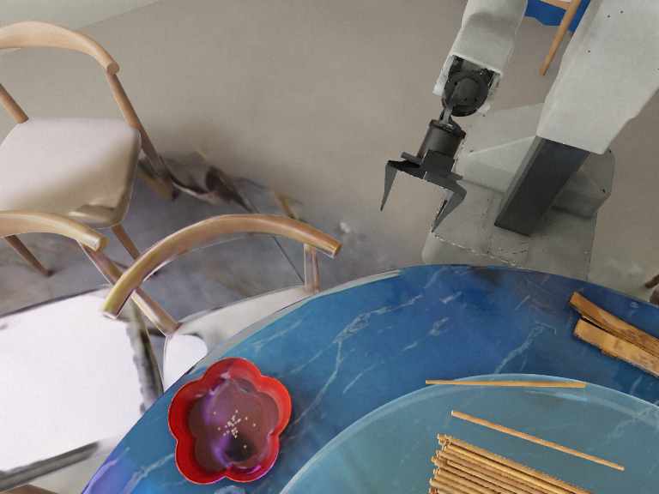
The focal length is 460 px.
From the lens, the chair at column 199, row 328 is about 1150 millimeters away.
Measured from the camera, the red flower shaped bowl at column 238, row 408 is 728 millimeters away.
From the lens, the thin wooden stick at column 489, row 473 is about 643 millimeters away.
